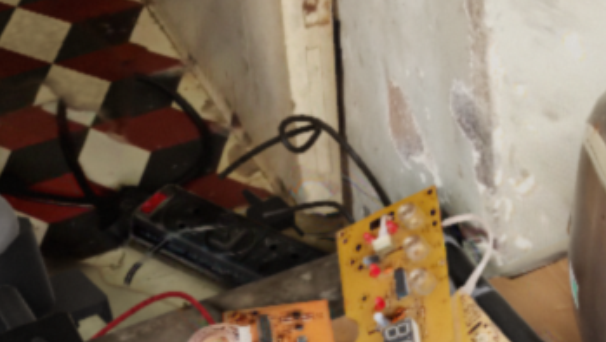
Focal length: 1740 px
How far is the spot at [230, 238] from where the picture was taken in cm?

The depth is 129.7cm.

Who is nearer to the camera, the spot at [448, 301] or the spot at [325, 125]?

The spot at [448, 301] is closer to the camera.

How far is the spot at [428, 235] from me, looking through this camera in cm?

105.3cm, roughly.

Compute the depth of the spot at [518, 280] in camera coordinates. (Unit: cm)

Close to 109.8cm.

Is the spot at [250, 124] less than 60cm away from where the picture was taken?

no

If I'm looking through this camera, how far away is the spot at [599, 124] in cm?

Depth: 94.2cm.

